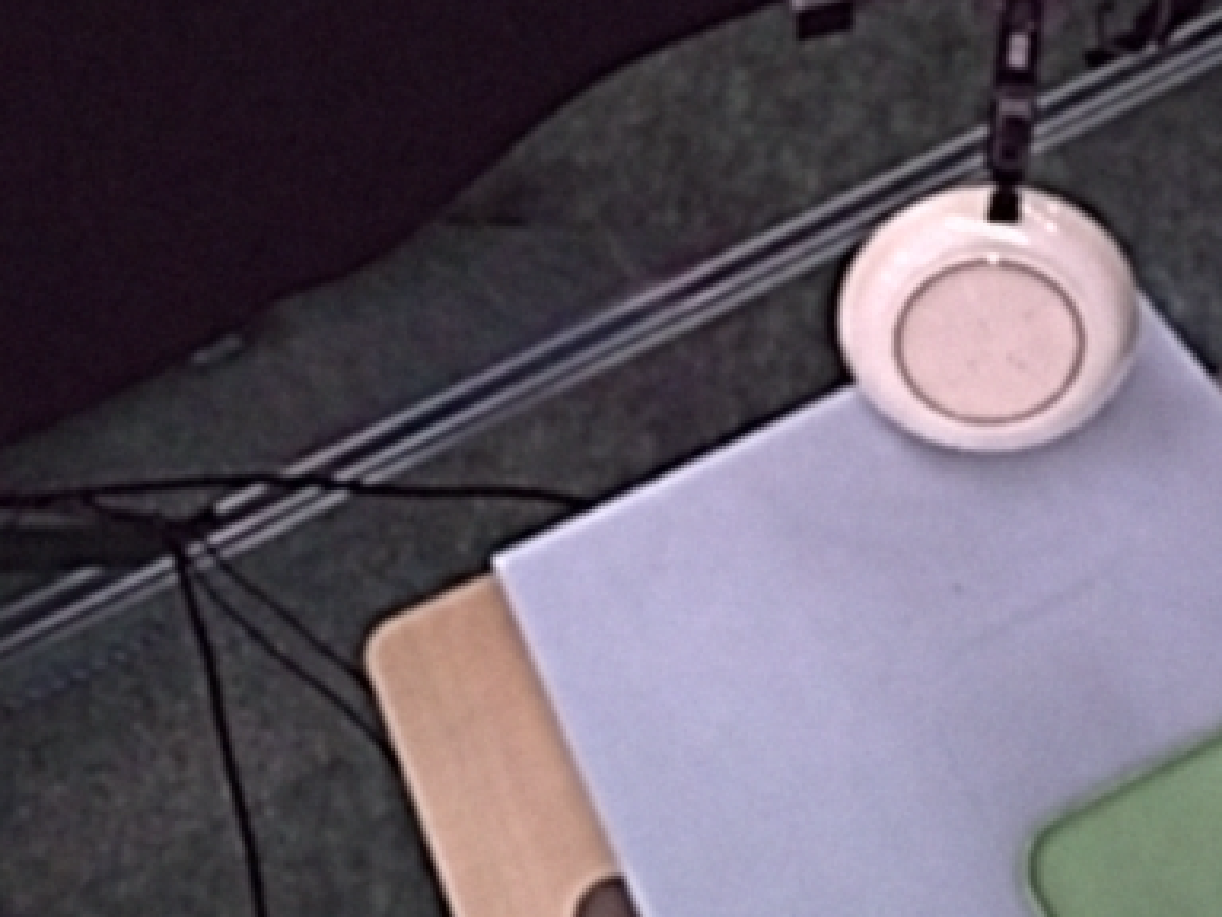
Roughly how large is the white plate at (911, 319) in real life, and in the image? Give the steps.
True size ≈ 17.5 cm
Edge pixels: (840, 316), (1138, 316)
Size in pixels = 1138 - 840 = 298 px
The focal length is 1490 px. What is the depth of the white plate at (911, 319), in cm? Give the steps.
Distance = focal length × true size / size in pixels = 1490 × 17.5 / 298 = 87.5 cm
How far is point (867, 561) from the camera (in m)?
0.970
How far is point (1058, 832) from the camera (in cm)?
85.3
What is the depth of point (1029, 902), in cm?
84.0
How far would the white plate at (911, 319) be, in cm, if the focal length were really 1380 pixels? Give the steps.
Distance = focal length × true size / size in pixels = 1380 × 17.5 / 298 = 81.0 cm
